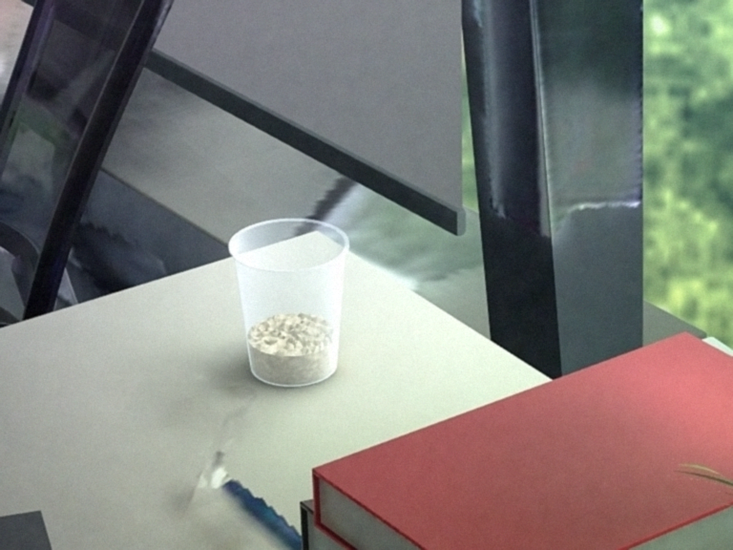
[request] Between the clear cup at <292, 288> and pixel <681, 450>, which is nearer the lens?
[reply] pixel <681, 450>
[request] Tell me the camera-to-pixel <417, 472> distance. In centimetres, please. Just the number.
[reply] 136
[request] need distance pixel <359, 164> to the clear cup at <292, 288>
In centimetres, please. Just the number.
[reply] 69
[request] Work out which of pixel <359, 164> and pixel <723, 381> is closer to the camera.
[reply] pixel <723, 381>
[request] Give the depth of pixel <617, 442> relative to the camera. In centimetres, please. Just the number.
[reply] 138
